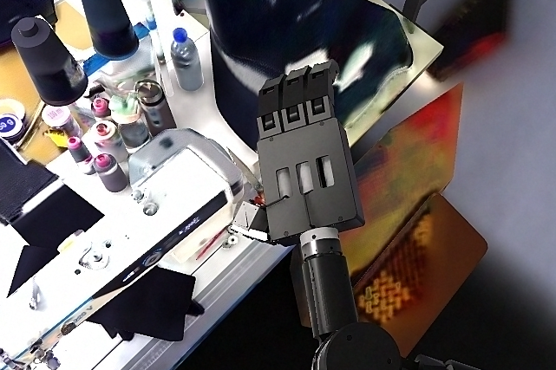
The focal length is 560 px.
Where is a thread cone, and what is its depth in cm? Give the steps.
Location: (109, 29)
Endpoints: (87, 24), (124, 8)
Apparent size = sqrt((124 - 87)^2 + (24 - 8)^2) = 40 px
Physical size ≈ 7.5 cm
Distance from the camera = focal length * physical size / apparent size = 560 * 7.5 / 40 = 105.0 cm
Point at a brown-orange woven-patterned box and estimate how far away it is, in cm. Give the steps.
Location: (392, 288)
Endpoints: (386, 247), (450, 298)
Apparent size = sqrt((450 - 386)^2 + (298 - 247)^2) = 82 px
Physical size ≈ 22.2 cm
Distance from the camera = focal length * physical size / apparent size = 560 * 22.2 / 82 = 151.6 cm
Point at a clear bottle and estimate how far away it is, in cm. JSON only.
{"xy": [186, 64], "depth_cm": 131.9}
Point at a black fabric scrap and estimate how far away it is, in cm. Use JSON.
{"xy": [7, 186], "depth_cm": 126.3}
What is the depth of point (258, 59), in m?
1.38
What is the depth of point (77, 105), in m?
1.33
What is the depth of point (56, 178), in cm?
128.5
